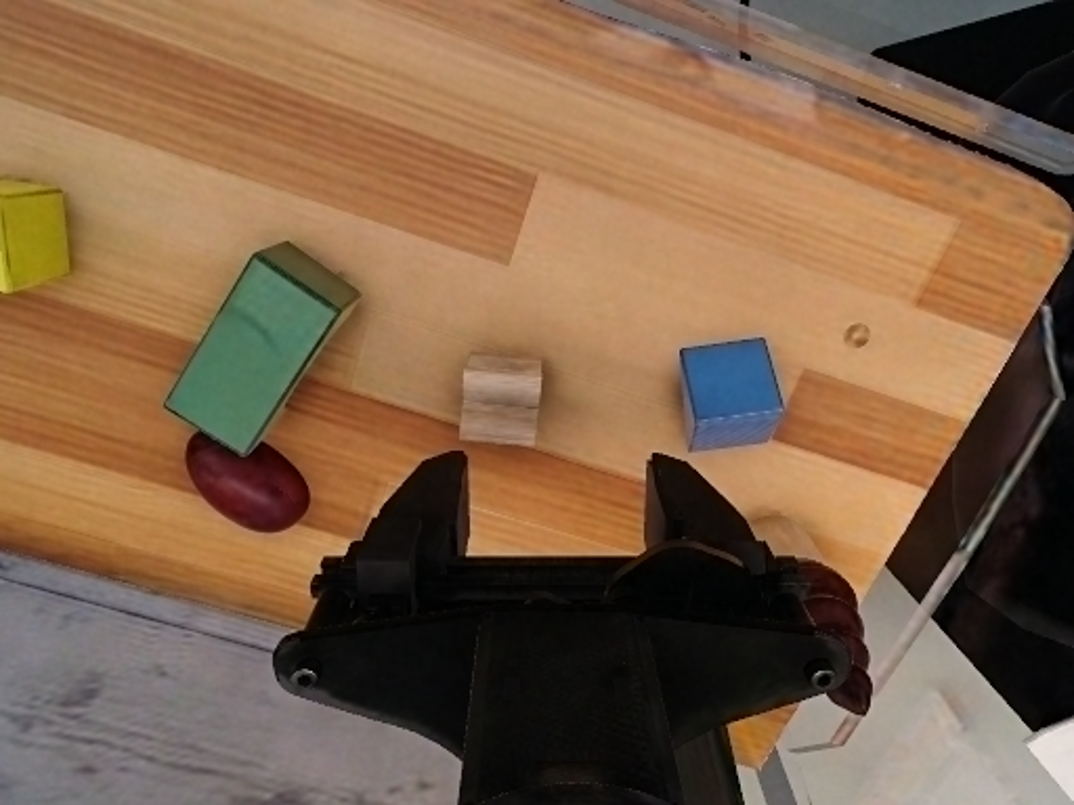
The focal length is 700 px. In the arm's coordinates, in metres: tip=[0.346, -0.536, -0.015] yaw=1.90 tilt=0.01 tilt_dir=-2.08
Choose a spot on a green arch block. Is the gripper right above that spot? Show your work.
Green arch block: pixel (307, 294)
Where the gripper would land: (553, 397)
Gap right in the image ≈ -0.072 m
Gap up in the image ≈ 0.043 m
Image right, in the arm's axes = (cos(yaw), sin(yaw)) = (cos(1.90), sin(1.90)) = (-0.323, 0.946)
Image up, in the arm's axes = (-sin(yaw), cos(yaw)) = (-0.946, -0.323)
Move = gap right × image right + gap up × image up = -0.072 × (-0.323, 0.946) + 0.043 × (-0.946, -0.323) = (-0.017, -0.082) m
Goal = tip + move = (0.346, -0.536) + (-0.017, -0.082) = (0.329, -0.618) m
Length of the move = √((-0.017)² + (-0.082)²) = 0.084 m
Lined up (within 0.02 m)? 0.084 ≥ 0.02, so no
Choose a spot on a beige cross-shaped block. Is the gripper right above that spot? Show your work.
Beige cross-shaped block: pixel (508, 390)
Where the gripper would land: (553, 397)
Gap right in the image ≈ -0.014 m
Gap up in the image ≈ 0.011 m
Image right, in the arm's axes = (cos(yaw), sin(yaw)) = (cos(1.90), sin(1.90)) = (-0.323, 0.946)
Image up, in the arm's axes = (-sin(yaw), cos(yaw)) = (-0.946, -0.323)
Move = gap right × image right + gap up × image up = -0.014 × (-0.323, 0.946) + 0.011 × (-0.946, -0.323) = (-0.006, -0.017) m
Goal = tip + move = (0.346, -0.536) + (-0.006, -0.017) = (0.340, -0.553) m
Length of the move = √((-0.006)² + (-0.017)²) = 0.018 m
Lined up (within 0.02 m)? 0.018 < 0.02, so yes
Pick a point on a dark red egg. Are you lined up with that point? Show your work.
Dark red egg: pixel (233, 485)
Where the gripper would land: (553, 397)
Gap right in the image ≈ -0.111 m
Gap up in the image ≈ -0.027 m
Image right, in the arm's axes = (cos(yaw), sin(yaw)) = (cos(1.90), sin(1.90)) = (-0.323, 0.946)
Image up, in the arm's axes = (-sin(yaw), cos(yaw)) = (-0.946, -0.323)
Move = gap right × image right + gap up × image up = -0.111 × (-0.323, 0.946) + (-0.027) × (-0.946, -0.323) = (0.061, -0.096) m
Goal = tip + move = (0.346, -0.536) + (0.061, -0.096) = (0.407, -0.632) m
Length of the move = √(0.061² + (-0.096)²) = 0.114 m
Lined up (within 0.02 m)? 0.114 ≥ 0.02, so no
